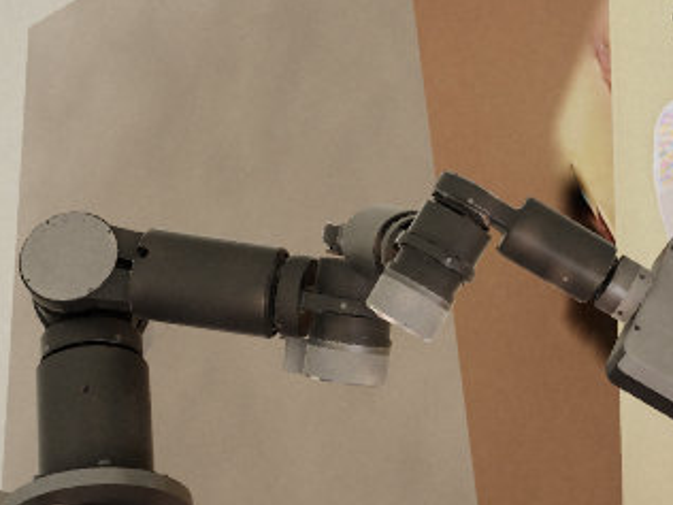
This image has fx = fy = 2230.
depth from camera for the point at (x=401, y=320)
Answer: 1.69 m
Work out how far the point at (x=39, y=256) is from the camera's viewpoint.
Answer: 2.01 m
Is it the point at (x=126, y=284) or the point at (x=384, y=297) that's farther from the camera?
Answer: The point at (x=126, y=284)
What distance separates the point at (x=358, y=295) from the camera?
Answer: 1.91 m
